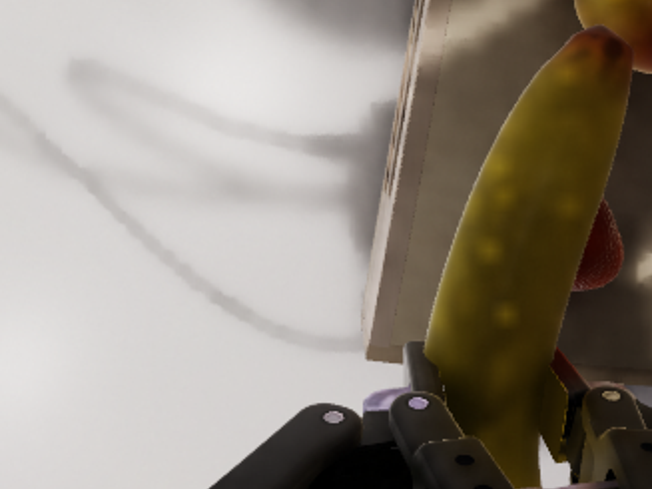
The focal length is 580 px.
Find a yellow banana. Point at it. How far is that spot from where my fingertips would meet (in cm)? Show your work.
Where the fingertips would meet: at (476, 368), depth ~ 17.0 cm
Yellow banana: at (493, 386), depth ~ 14.1 cm
Forward = object depth - fingertip depth = 14.1 - 17.0 = -2.9 cm
Right of the fingertips ~ 0.0 cm
Down from the fingertips ~ -0.2 cm
Total distance = sqrt(forward**2 + right**2 + down**2) = sqrt((-2.9)**2 + 0.0**2 + (-0.2)**2) = 2.9 cm
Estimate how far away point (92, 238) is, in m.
0.272
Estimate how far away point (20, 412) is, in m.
0.289
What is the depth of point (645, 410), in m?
0.126
